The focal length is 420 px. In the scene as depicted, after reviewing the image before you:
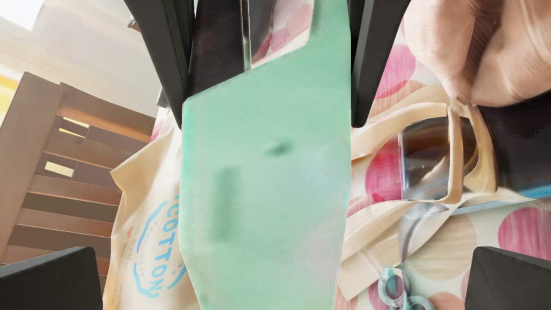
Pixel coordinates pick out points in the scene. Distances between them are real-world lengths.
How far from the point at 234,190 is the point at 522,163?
22.4cm

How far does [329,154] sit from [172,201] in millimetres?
394

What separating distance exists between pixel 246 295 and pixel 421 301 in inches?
8.95

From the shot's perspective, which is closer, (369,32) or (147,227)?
(369,32)

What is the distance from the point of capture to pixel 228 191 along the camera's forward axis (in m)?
0.095

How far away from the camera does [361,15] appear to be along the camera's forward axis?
0.125 metres

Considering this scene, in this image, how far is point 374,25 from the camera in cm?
10.0

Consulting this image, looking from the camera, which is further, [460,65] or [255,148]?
[460,65]

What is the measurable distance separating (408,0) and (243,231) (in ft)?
0.214

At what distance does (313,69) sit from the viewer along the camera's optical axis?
0.379ft

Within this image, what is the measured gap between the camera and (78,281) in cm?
6.9

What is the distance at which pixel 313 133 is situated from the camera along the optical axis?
104 mm

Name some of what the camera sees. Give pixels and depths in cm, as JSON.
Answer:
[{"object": "wooden chair", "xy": [19, 168], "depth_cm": 68.4}, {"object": "teal scissors", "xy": [401, 302], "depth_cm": 28.5}]

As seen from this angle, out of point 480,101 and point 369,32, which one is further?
point 480,101

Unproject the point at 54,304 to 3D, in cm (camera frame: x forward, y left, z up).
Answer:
(6.1, 3.3, -2.2)

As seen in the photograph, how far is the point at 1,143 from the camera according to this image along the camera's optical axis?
675 millimetres

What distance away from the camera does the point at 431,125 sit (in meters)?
0.312

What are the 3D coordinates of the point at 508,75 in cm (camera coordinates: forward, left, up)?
(24.8, -13.9, 4.8)
